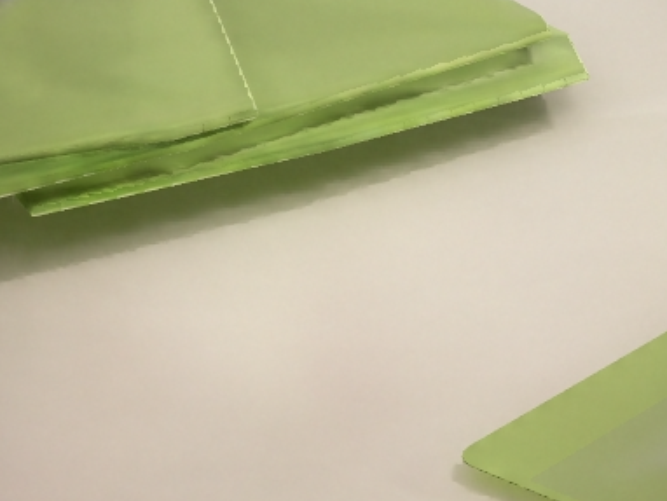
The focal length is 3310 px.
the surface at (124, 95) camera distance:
542 millimeters.
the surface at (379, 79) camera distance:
554 millimeters.
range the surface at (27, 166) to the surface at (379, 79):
66 millimeters.
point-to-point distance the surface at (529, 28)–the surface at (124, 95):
77 millimeters.
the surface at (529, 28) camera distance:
576 millimeters.
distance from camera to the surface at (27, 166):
523 millimeters.
